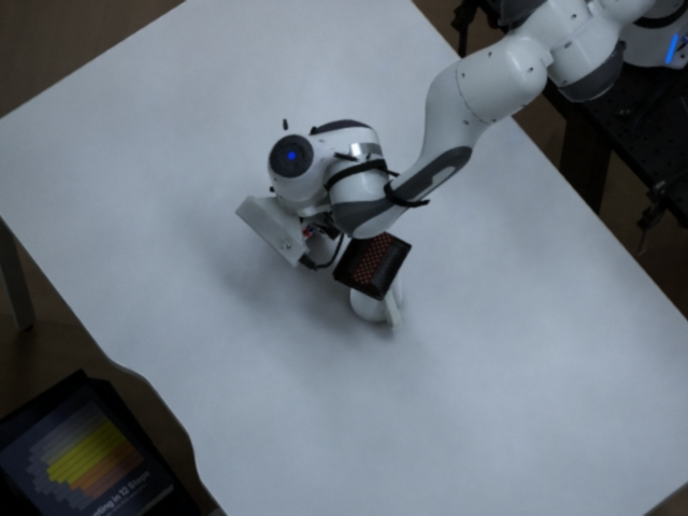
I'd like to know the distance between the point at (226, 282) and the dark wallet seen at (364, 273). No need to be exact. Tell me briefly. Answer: About 28cm apart.
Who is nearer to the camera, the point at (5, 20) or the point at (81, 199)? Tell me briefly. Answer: It's the point at (81, 199).
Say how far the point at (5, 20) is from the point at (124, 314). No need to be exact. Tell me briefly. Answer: About 126cm.
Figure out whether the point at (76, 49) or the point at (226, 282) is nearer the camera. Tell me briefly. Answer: That would be the point at (226, 282).
